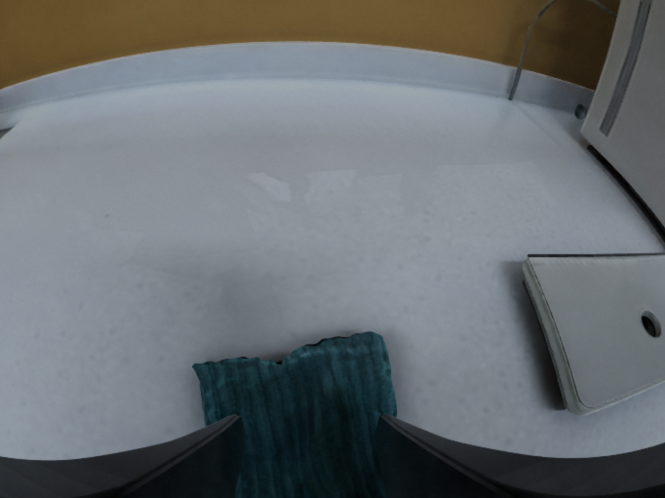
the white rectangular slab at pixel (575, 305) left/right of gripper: right
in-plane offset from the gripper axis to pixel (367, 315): 31mm right, 16mm down
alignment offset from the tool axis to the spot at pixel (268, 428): 16mm left, 20mm down
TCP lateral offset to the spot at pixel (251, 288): 33mm left
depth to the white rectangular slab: 137mm
